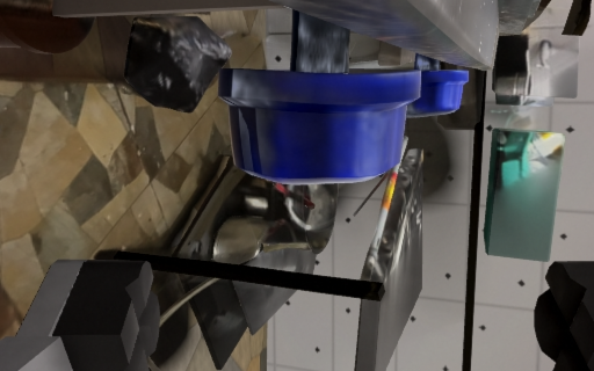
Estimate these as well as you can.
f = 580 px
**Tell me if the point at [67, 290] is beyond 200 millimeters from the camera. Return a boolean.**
False

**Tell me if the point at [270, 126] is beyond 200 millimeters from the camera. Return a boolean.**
False

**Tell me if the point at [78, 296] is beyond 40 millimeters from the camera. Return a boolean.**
True

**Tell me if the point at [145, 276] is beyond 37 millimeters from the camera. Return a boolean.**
True

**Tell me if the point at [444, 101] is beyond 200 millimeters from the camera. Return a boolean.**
True

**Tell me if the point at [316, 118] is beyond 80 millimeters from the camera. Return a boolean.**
True

